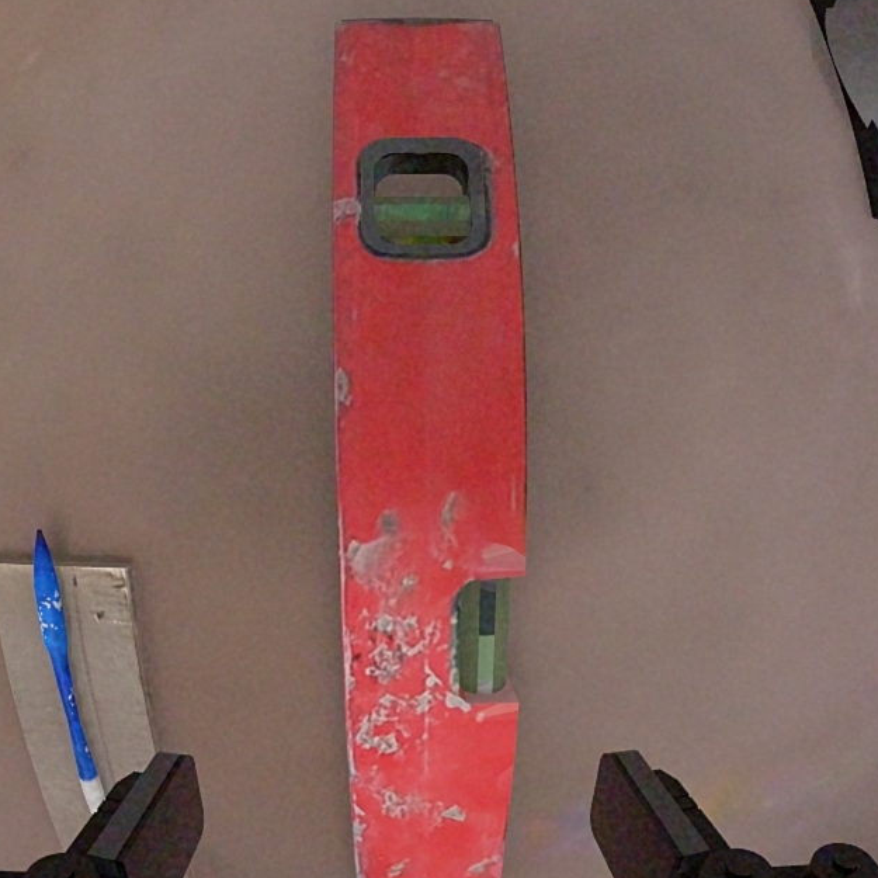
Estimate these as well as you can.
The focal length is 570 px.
Q: which way in the cam pic up or down so the jaws face the red spirit level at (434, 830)
A: down
Q: Compute the displacement from the fingertips to the point at (401, 596) in the end-effector frame. In cm, please. No need to be exact.
A: right by 0 cm / up by 2 cm / forward by 7 cm
Q: Tell me the sideways offset of the point at (120, 750) relative to the end effector. In cm, please. No need to be exact.
A: left by 12 cm
Q: If the end effector should aim straight at the point at (378, 202), what in-plane move is needed in cm? No need to be exact.
A: left by 1 cm / up by 15 cm
